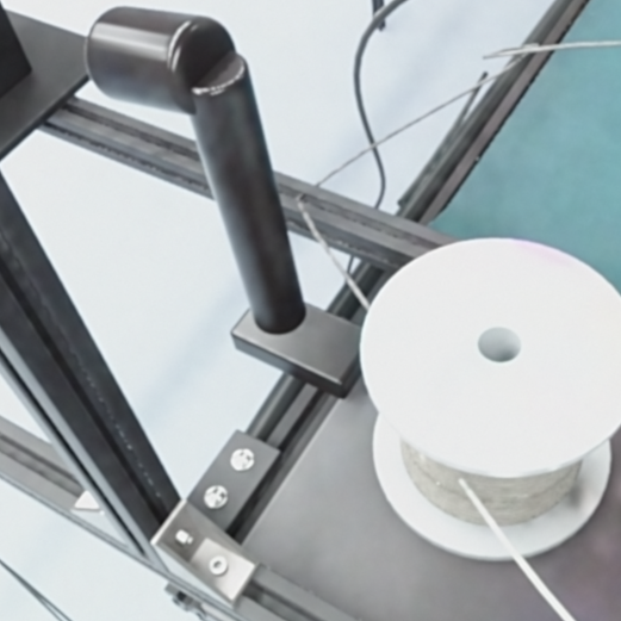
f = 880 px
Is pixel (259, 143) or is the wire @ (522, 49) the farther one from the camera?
It's the wire @ (522, 49).
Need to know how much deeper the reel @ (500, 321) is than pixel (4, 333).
0.105 m.
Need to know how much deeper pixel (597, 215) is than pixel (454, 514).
Roughly 0.090 m farther from the camera.
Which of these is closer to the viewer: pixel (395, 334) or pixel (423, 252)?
It looks like pixel (395, 334) is nearer.
